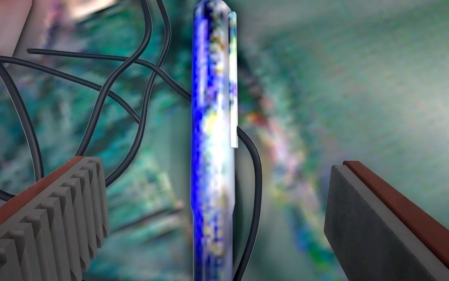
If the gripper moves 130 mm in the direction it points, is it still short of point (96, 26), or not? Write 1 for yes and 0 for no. 0
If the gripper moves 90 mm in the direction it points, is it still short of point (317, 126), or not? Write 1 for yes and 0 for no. 0
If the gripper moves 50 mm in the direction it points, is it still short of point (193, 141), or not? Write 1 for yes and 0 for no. 0
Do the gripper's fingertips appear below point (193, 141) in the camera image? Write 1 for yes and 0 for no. 1
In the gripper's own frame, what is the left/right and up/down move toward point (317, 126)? right 37 mm, up 5 mm
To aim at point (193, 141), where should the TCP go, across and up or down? left 9 mm, up 2 mm
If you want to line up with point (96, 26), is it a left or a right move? left
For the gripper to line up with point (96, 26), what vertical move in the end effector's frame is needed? up 41 mm
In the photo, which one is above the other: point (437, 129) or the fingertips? point (437, 129)
